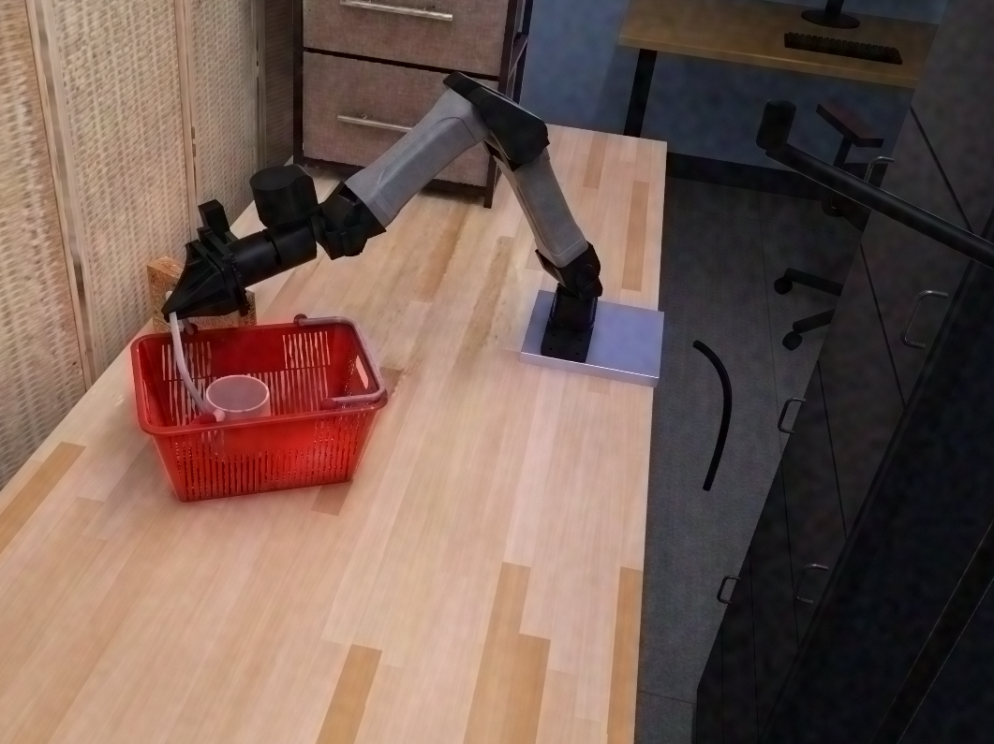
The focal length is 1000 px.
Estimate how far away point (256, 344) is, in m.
1.279
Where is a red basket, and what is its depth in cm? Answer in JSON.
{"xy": [260, 437], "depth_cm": 114.8}
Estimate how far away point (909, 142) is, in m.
1.221
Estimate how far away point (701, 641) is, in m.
2.125
